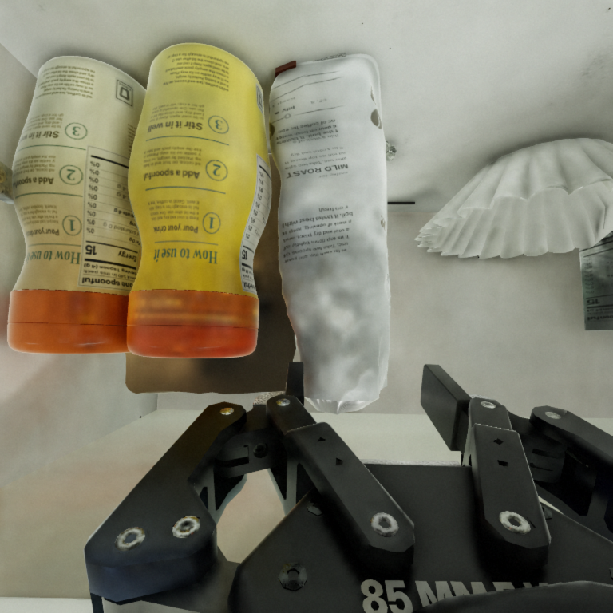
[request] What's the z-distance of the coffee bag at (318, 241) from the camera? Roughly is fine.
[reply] 8 inches
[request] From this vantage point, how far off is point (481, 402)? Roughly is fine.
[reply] 5 inches
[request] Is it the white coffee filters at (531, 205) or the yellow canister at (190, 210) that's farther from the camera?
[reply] the white coffee filters
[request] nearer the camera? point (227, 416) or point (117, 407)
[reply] point (227, 416)
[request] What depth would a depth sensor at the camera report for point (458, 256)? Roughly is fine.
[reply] 16 inches
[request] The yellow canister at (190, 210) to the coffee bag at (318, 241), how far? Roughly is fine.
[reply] 3 inches
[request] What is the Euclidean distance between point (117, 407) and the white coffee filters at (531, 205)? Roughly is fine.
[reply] 19 inches
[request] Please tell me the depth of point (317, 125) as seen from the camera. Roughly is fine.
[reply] 8 inches
